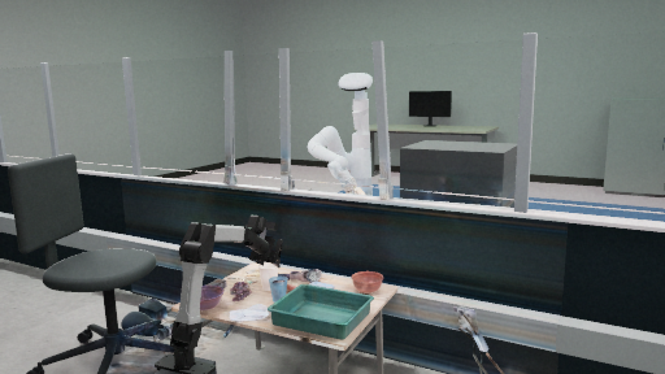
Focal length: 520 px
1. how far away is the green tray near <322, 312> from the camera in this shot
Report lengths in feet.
6.8 ft
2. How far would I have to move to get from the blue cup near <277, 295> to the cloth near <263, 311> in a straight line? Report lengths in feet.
0.3 ft
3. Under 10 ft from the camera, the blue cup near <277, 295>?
Yes
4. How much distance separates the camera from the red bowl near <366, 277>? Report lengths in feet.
7.7 ft
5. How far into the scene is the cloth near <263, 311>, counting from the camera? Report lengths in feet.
6.8 ft
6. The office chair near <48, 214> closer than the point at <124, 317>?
Yes
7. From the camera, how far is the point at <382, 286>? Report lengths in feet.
7.6 ft
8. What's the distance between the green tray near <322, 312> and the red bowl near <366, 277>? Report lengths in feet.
1.1 ft
